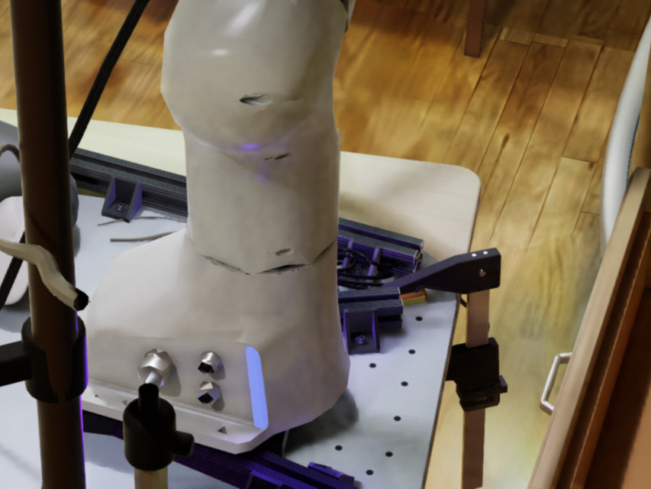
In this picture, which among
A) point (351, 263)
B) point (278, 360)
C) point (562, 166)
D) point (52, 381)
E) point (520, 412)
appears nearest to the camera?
point (52, 381)

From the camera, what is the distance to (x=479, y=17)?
12.112ft

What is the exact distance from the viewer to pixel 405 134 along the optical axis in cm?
356.3

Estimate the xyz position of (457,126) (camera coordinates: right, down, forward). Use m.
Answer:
(0.209, -0.187, 3.584)

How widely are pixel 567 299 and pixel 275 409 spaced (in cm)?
165.2

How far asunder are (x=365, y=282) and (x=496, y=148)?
5.651 ft

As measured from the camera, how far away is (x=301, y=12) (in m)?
1.436

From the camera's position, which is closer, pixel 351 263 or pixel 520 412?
pixel 351 263

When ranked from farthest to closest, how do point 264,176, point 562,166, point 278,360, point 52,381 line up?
point 562,166, point 278,360, point 264,176, point 52,381

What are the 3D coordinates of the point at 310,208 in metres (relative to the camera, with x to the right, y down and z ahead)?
(-0.010, -0.025, 1.573)

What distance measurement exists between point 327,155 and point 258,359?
0.171 metres

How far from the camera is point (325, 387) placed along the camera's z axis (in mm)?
1685

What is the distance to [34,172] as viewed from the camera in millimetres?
1232

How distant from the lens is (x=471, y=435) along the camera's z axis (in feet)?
6.429

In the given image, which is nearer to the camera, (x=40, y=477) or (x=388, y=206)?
(x=40, y=477)

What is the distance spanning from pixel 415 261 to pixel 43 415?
22.58 inches

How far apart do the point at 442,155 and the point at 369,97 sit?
186mm

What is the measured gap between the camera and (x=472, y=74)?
3695 millimetres

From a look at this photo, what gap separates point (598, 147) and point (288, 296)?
1998 millimetres

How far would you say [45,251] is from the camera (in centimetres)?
115.4

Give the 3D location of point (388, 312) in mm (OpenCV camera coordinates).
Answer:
(50, 55, 1808)

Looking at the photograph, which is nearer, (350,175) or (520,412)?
(350,175)

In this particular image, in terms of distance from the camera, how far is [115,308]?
1666mm
